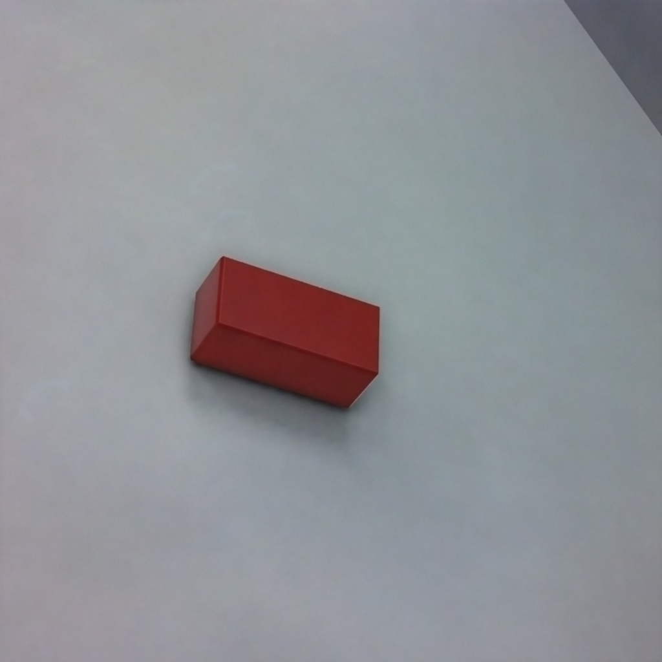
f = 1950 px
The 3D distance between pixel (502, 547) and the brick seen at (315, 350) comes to 64 mm.
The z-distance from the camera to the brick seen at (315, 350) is 430 mm.
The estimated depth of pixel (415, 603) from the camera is 425 mm.
